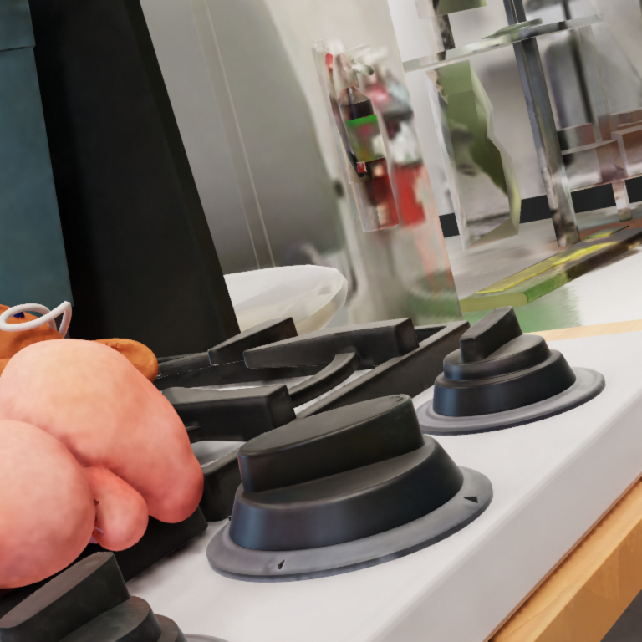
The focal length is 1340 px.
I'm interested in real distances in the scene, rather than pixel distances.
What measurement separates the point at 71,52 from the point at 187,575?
283 millimetres

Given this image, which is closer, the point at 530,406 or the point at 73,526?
the point at 73,526

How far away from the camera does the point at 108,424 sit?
0.864 ft

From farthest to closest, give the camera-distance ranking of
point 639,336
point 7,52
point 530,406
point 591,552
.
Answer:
point 7,52 → point 639,336 → point 530,406 → point 591,552

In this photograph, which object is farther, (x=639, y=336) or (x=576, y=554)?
(x=639, y=336)

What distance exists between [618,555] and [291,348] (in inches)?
5.78

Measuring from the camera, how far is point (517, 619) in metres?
0.24

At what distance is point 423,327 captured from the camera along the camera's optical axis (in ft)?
1.36

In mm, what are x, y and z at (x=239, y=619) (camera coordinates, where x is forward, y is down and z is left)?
(238, 53, 14)

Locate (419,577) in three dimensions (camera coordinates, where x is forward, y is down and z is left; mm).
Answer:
(236, 45, -17)

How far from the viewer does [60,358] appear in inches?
10.47

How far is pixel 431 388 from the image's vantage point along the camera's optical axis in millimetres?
379

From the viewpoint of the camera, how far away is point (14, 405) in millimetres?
265

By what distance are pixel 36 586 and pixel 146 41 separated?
278 millimetres

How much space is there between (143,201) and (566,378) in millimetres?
218

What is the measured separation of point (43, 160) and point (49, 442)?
0.840ft

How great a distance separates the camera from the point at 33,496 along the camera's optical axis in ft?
0.79

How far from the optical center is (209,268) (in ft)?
1.62

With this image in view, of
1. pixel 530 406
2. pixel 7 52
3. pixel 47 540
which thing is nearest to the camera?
pixel 47 540

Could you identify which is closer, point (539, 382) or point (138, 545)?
point (138, 545)

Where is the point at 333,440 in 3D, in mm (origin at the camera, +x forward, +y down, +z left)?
(265, 24, -2)

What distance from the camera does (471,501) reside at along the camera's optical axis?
0.26 m
